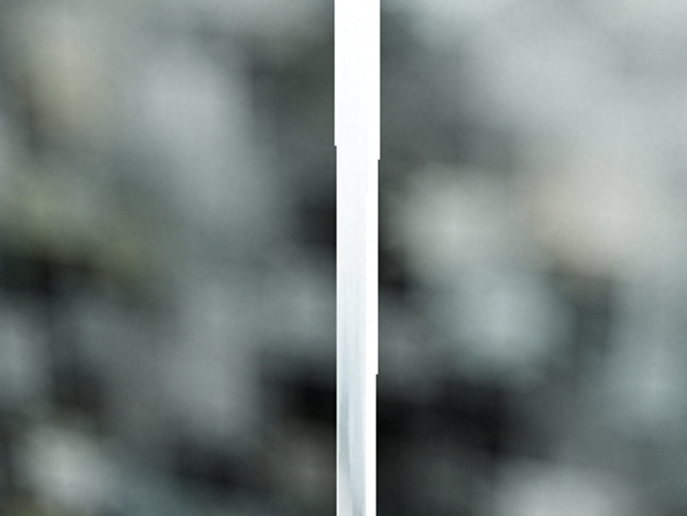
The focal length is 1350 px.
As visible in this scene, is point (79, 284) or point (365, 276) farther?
point (79, 284)

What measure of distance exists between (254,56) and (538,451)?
1.446 feet

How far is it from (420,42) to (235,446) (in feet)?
1.515

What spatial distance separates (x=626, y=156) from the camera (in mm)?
1110

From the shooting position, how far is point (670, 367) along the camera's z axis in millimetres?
1163

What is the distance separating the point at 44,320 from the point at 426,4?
1.732 feet

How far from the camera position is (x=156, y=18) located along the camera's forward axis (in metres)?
1.216

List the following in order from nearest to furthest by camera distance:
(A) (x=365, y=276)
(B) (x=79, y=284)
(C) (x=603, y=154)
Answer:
(C) (x=603, y=154), (A) (x=365, y=276), (B) (x=79, y=284)

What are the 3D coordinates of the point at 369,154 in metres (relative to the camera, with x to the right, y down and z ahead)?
(0.022, -0.088, 1.162)

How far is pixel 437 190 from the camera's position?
118.0 centimetres

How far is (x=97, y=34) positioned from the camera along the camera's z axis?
4.078 ft

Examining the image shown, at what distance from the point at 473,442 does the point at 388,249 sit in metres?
0.201

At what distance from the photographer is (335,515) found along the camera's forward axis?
1.343m

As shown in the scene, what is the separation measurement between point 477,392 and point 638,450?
154mm

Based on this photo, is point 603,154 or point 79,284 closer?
point 603,154

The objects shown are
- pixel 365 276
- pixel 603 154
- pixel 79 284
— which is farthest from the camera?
pixel 79 284

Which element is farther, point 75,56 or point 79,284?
point 79,284

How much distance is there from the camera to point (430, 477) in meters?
1.289

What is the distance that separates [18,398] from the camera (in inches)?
56.36

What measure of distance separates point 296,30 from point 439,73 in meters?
0.132

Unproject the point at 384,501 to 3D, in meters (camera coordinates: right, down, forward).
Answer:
(0.040, 0.238, 1.316)

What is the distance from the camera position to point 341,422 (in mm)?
1265

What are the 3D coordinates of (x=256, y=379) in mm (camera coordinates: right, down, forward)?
(-84, 118, 1317)
